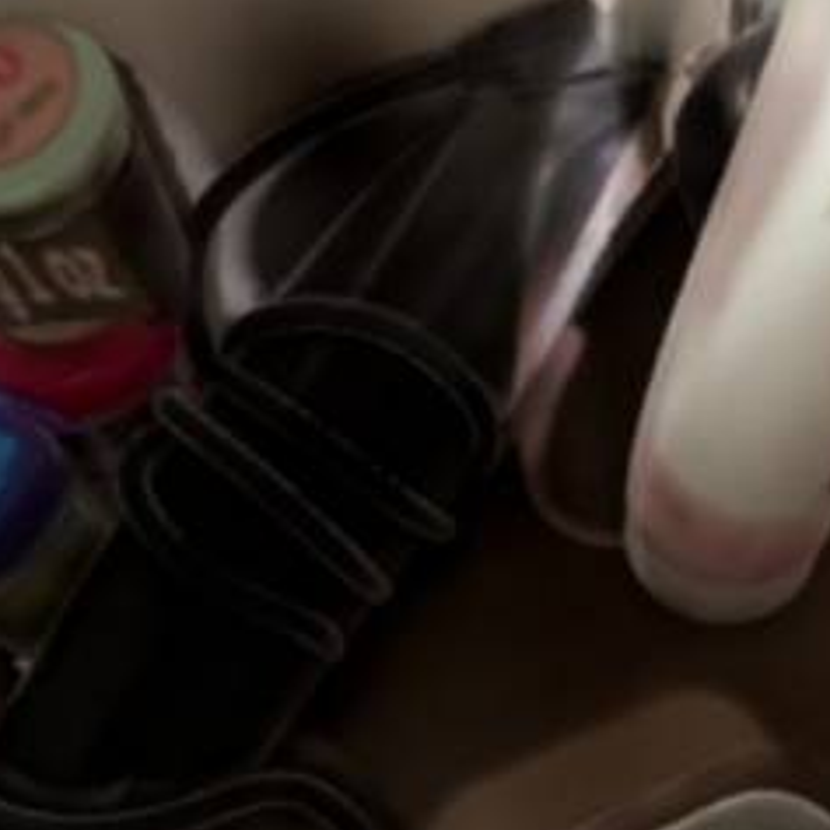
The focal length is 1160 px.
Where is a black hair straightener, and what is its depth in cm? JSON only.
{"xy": [558, 173], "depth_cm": 32.6}
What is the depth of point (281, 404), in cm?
27.3
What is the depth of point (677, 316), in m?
0.25
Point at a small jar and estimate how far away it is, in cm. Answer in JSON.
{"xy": [85, 288], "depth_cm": 24.5}
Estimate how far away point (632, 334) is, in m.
0.35
